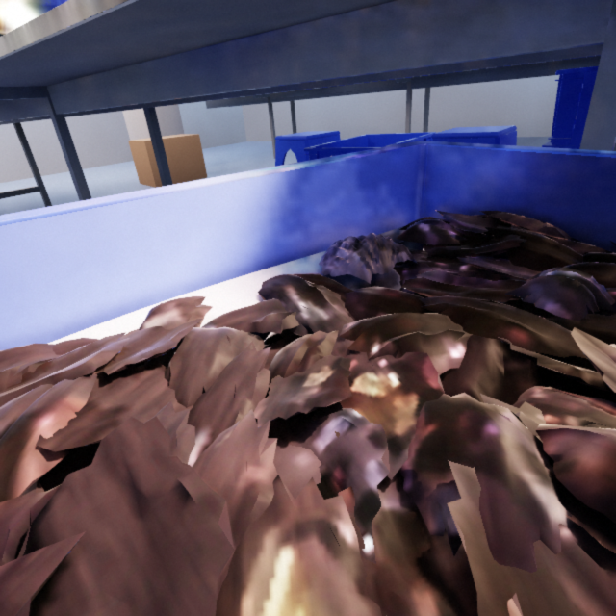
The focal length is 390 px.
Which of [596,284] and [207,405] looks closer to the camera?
[207,405]

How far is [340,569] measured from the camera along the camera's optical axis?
11.2 cm

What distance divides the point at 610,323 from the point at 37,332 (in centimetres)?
31.3

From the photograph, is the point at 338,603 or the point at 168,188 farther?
the point at 168,188

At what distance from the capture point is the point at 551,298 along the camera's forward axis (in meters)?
0.214

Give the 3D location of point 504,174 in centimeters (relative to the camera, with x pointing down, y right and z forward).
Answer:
(-11.7, 17.2, 34.1)

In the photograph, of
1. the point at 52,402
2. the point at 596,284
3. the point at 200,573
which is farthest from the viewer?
the point at 596,284

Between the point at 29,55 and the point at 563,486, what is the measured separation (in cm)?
117.3

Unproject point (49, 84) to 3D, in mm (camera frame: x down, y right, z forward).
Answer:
(-849, -980, 1478)

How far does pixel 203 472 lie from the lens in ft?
0.473

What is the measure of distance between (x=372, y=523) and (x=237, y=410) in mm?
75

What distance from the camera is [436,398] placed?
0.164 meters

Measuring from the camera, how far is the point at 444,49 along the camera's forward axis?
63.6cm

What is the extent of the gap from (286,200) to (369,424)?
202mm

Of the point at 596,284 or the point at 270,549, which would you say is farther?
the point at 596,284

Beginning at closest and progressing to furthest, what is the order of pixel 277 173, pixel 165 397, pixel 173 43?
pixel 165 397 < pixel 277 173 < pixel 173 43

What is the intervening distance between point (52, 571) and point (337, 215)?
30.0 centimetres

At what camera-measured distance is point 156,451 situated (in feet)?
0.425

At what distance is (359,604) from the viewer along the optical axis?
10.5 cm

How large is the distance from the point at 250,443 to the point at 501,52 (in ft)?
2.280

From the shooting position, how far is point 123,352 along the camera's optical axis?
0.201 metres

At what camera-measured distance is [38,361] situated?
193 mm

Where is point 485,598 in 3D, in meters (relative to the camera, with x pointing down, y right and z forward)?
(0.075, 0.046, 0.101)
